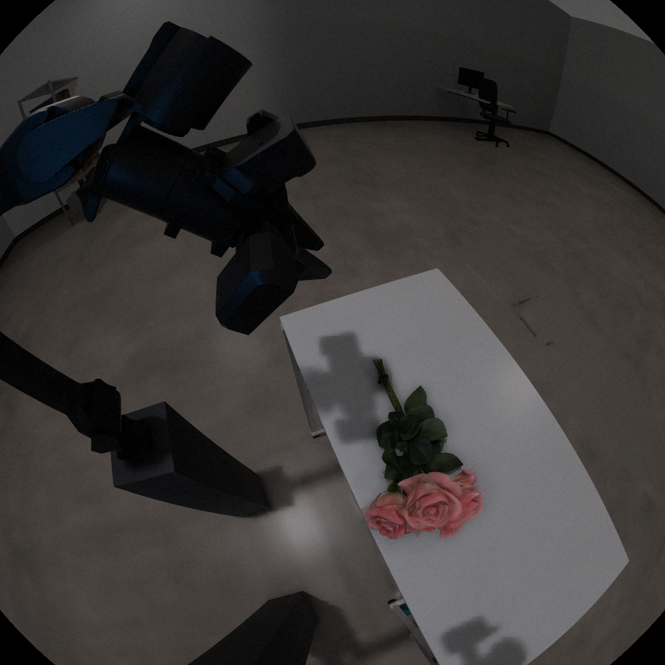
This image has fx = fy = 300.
In this photo, of the pink rose bouquet at [437, 503] and point [475, 412], the one closer to the camera is the pink rose bouquet at [437, 503].
Along the camera's viewing axis, point [421, 250] is 189.8 cm out.
Point [298, 547] sits 90.6 cm from the camera.
Point [304, 327] appears at a camera distance of 58.5 cm.
